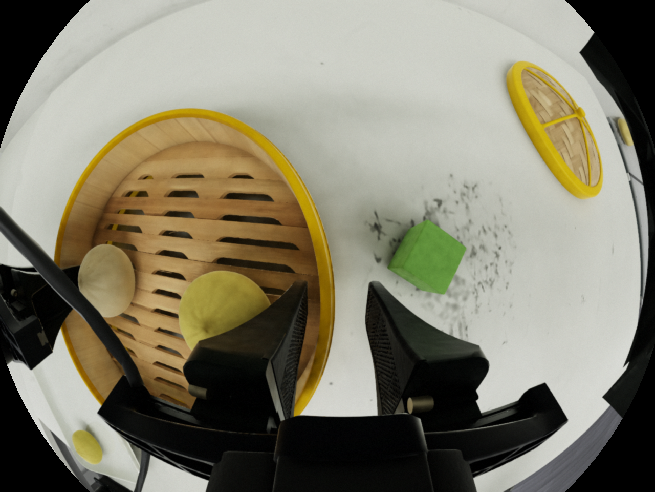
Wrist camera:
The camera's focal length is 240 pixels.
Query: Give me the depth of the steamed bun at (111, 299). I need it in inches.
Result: roughly 4.1 in
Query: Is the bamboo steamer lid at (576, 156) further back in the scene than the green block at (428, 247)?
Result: yes
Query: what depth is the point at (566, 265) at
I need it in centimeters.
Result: roughly 16.5 cm
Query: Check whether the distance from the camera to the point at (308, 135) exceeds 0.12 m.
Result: yes
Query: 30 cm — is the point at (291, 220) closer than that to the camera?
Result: yes
